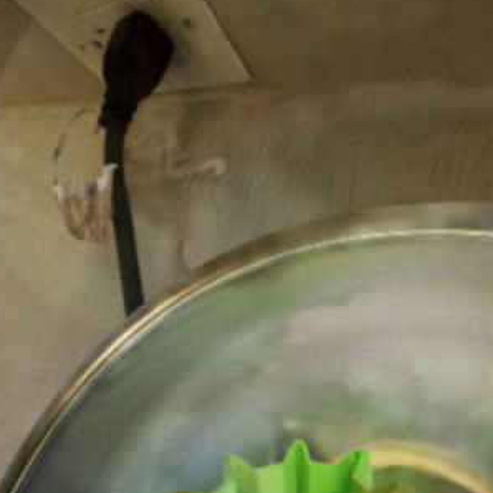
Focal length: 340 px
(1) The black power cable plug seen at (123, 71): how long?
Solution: 60 millimeters.
